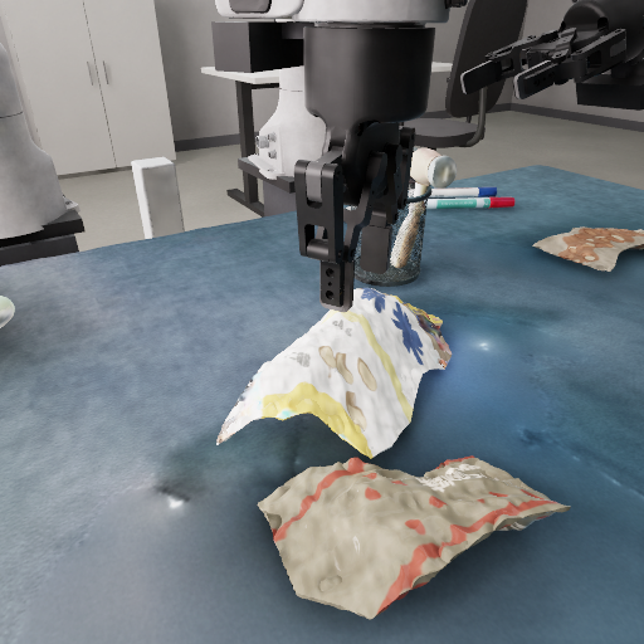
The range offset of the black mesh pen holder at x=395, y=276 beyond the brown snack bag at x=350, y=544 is 323 mm.
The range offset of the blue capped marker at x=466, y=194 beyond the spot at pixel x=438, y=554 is 598 mm.
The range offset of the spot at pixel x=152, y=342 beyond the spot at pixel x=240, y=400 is 109 mm.
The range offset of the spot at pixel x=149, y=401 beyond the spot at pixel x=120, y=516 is 91 mm.
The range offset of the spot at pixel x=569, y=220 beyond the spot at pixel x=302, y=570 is 493 mm.
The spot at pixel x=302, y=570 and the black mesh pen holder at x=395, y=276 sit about 381 mm from each other.
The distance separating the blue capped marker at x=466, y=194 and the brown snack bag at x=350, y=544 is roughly 696 mm.
